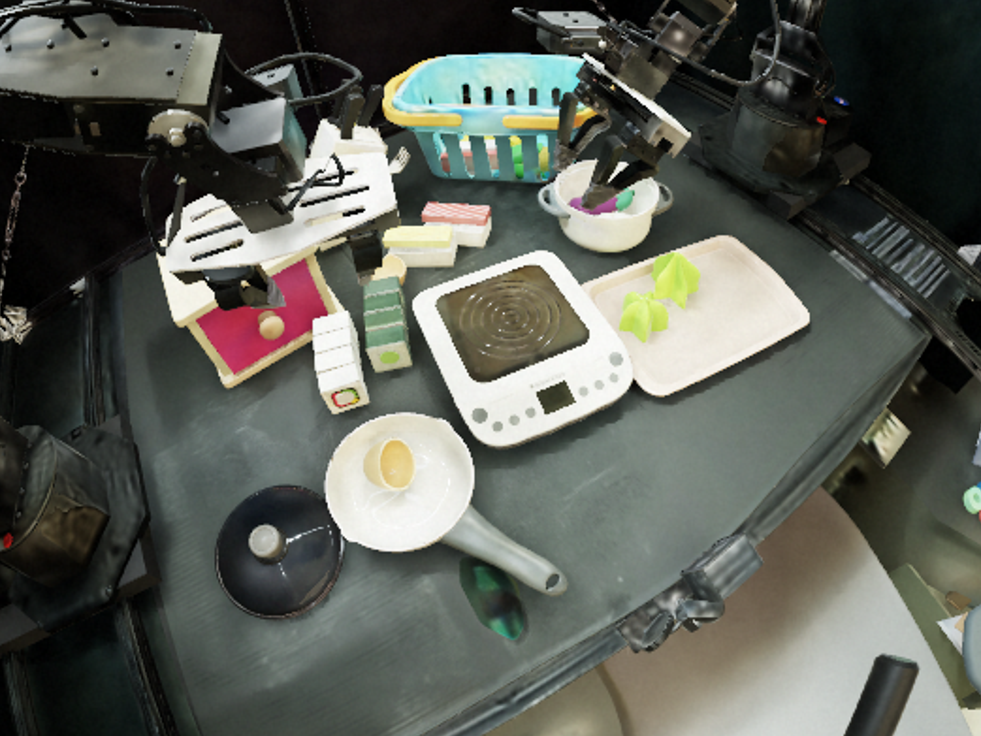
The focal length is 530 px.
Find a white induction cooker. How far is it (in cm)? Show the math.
Position in the image: (535, 341)
Endpoints: (444, 381), (600, 311)
Span in pixels = √((600 − 444)² + (381 − 311)²) = 171 px
Physical span ≈ 15.5 cm
Depth = focal length × physical span ÷ span in pixels = 530 × 15.5 ÷ 171 = 48.0 cm
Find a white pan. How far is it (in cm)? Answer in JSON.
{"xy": [439, 509], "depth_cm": 40.7}
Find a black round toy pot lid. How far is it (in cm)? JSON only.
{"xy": [253, 563], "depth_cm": 37.9}
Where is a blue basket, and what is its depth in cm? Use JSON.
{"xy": [488, 121], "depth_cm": 55.7}
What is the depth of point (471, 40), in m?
0.755
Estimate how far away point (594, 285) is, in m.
0.519
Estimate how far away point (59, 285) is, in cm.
65.1
